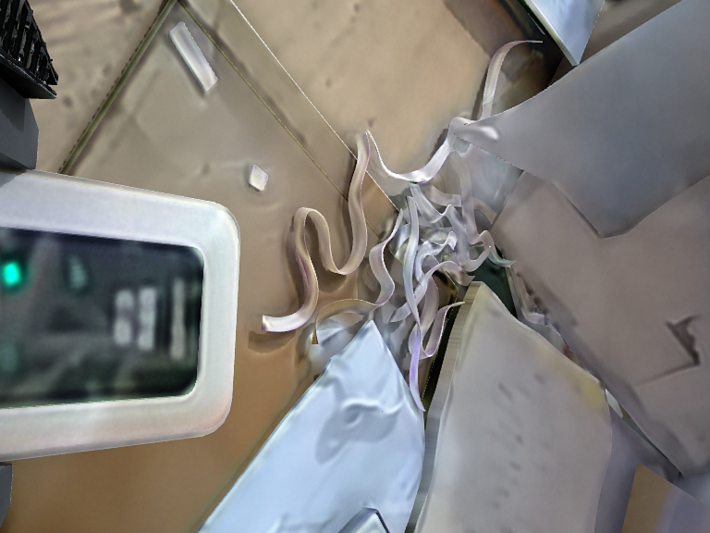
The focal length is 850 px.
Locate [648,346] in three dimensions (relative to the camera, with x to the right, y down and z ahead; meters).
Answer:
(0.182, 0.050, 0.526)

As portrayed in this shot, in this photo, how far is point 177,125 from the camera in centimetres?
29.4

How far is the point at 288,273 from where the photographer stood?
0.338m

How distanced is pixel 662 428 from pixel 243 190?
1.230 ft

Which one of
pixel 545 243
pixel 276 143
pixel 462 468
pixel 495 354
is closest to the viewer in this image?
pixel 276 143

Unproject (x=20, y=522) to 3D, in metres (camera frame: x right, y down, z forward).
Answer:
(-0.095, 0.073, 0.245)

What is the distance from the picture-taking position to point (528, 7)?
496mm

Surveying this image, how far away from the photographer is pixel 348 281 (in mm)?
368

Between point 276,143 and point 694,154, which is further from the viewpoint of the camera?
point 694,154

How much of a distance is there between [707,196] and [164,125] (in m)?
0.308

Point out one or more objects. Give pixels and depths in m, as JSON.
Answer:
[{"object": "worn beige notebook", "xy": [527, 448], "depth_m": 0.467}]

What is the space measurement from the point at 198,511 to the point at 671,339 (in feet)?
1.112

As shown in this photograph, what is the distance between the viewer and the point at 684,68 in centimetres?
42.3

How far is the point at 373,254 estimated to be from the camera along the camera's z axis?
0.373 m

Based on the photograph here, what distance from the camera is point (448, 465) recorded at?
16.08 inches

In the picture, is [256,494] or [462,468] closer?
[256,494]

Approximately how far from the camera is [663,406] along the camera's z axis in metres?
0.552
